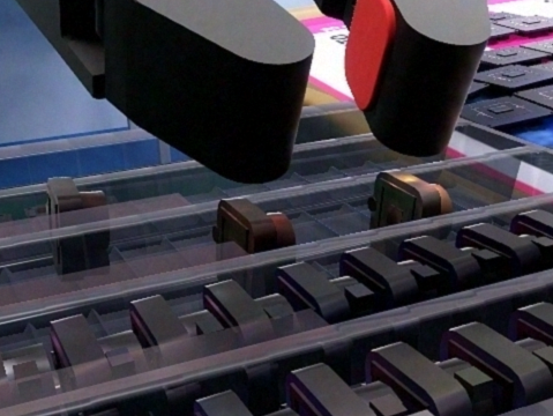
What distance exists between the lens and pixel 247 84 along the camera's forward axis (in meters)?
0.202

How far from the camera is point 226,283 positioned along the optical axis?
14.8 centimetres

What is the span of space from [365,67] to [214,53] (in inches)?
2.41

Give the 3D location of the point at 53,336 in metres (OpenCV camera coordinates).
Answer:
(-0.037, 0.022, 0.134)

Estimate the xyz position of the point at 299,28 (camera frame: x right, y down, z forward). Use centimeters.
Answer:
(0.6, -4.6, 21.2)

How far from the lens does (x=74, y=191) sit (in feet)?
0.637

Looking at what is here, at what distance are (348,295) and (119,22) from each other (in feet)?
0.365

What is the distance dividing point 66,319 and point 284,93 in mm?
91

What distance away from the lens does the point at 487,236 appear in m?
0.164

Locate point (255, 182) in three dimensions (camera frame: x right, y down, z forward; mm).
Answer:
(-6, -7, 222)

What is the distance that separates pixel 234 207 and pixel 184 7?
0.060m

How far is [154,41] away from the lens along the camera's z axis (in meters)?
0.212

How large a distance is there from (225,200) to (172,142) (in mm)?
50

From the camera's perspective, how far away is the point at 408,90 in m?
0.231

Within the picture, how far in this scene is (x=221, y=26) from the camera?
8.13 inches

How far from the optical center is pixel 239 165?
21.8cm

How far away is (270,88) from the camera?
0.663 ft
